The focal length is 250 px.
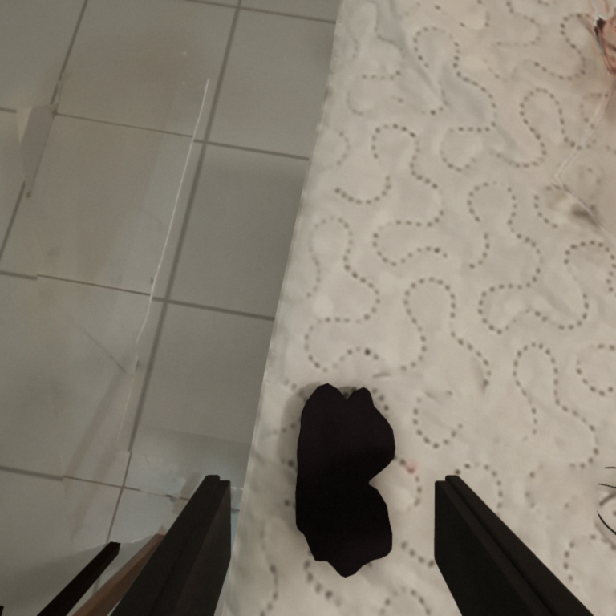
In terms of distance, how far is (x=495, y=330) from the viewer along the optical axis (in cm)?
9.9

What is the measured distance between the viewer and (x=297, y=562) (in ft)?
0.29

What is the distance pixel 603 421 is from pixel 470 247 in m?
0.08

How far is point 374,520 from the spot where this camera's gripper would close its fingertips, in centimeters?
2.3

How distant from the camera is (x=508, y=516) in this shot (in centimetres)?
9.1

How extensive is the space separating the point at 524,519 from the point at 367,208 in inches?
5.17

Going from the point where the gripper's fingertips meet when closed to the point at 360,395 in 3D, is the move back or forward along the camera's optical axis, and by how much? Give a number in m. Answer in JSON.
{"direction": "forward", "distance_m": 0.020}

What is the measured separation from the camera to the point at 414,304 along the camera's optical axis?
100 millimetres

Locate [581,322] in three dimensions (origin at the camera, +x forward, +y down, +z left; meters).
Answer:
(0.100, 0.006, -0.109)

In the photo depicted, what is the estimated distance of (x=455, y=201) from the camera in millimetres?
104

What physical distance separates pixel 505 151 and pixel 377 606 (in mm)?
181

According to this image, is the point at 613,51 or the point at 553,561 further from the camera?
the point at 613,51

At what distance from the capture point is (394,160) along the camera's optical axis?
10.8cm

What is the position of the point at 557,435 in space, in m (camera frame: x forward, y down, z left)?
(0.094, 0.048, -0.094)

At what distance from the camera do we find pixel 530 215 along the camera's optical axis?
10.3 cm

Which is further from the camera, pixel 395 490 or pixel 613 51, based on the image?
pixel 613 51

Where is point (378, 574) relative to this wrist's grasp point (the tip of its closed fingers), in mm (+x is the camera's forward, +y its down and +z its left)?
(19, 36, -18)

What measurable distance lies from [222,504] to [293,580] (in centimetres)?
5.6

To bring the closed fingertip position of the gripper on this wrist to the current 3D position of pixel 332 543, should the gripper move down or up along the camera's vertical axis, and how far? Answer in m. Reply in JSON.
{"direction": "down", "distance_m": 0.018}

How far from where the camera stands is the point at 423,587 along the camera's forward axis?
8.8 centimetres

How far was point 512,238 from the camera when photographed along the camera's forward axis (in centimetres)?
10.2

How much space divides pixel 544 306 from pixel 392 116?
0.10 metres

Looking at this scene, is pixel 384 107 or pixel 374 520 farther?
pixel 384 107

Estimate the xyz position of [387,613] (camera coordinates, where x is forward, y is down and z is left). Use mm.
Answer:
(86, 106, -28)

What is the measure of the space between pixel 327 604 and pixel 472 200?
16.1cm
